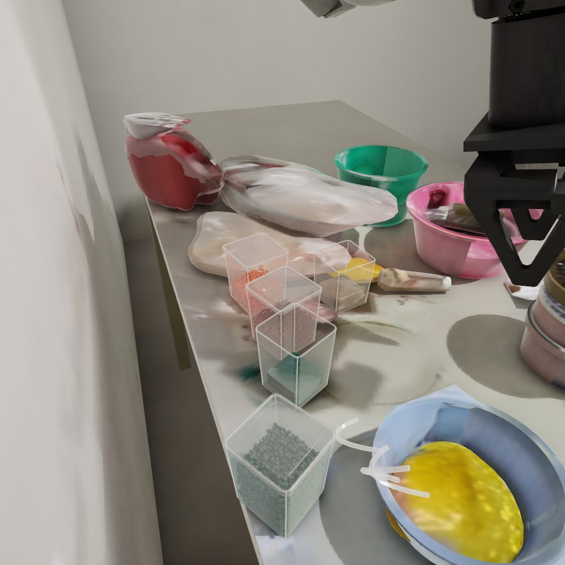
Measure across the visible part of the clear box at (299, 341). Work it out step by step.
Actual size ≈ 7.8 cm
Edges: (270, 391), (316, 314)
Apparent size = √((316 - 270)² + (391 - 314)²) = 90 px
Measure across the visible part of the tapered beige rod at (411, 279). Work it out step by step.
Actual size ≈ 6.9 cm
Edges: (378, 279), (441, 279)
Apparent size = 441 - 378 = 63 px
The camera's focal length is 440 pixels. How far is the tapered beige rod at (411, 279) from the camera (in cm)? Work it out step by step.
Distance = focal length × actual size / apparent size = 440 × 6.9 / 63 = 48.2 cm
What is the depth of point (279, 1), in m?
1.743
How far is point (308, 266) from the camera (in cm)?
49.3
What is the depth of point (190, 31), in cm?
166.8
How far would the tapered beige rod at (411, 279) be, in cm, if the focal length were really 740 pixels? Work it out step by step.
Distance = focal length × actual size / apparent size = 740 × 6.9 / 63 = 81.0 cm
